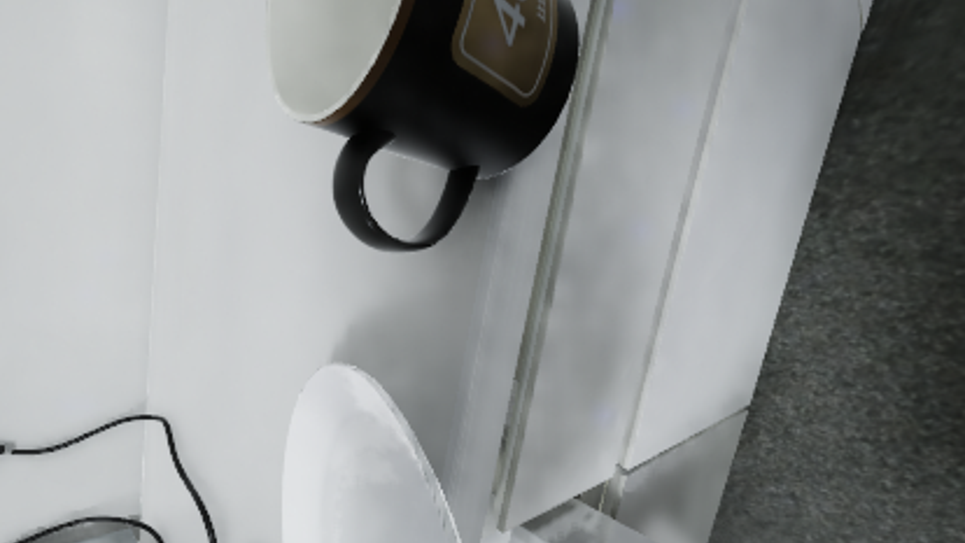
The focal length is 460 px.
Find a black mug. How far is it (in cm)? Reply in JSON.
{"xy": [472, 54], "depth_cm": 14.7}
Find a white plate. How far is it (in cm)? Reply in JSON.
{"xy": [341, 462], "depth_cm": 23.0}
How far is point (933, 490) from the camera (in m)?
0.738
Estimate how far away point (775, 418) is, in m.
0.882
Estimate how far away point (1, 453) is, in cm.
53.9
